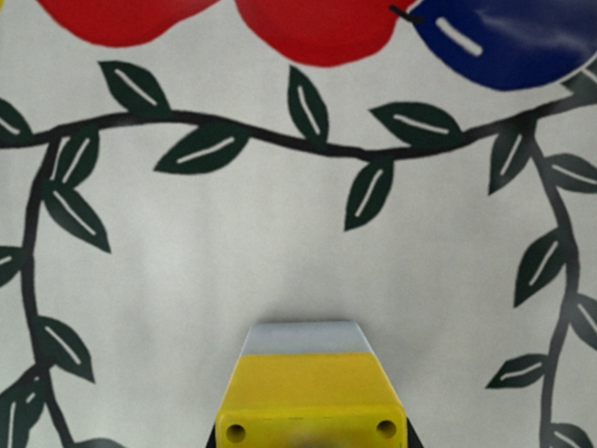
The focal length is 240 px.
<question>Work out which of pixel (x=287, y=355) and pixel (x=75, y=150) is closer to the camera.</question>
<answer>pixel (x=287, y=355)</answer>
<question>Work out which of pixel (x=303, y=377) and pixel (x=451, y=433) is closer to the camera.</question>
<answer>pixel (x=303, y=377)</answer>
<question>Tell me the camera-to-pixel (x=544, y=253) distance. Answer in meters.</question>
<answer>0.152</answer>
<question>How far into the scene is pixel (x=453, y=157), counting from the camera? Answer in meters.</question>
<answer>0.147</answer>
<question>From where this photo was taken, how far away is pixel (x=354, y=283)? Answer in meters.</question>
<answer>0.153</answer>
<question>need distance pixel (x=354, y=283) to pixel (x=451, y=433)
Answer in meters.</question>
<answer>0.120</answer>
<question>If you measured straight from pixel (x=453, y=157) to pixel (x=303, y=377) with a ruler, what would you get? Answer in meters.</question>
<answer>0.147</answer>
